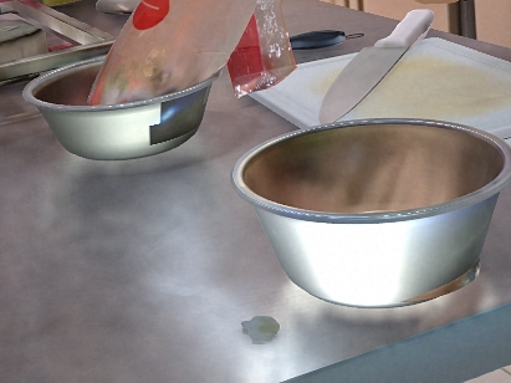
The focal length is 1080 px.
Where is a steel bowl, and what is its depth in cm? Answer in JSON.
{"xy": [367, 259], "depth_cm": 61.8}
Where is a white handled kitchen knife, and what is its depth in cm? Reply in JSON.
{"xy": [357, 82], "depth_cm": 106.7}
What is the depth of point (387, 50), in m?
1.163
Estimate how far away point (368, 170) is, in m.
0.753
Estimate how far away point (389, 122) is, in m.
0.749
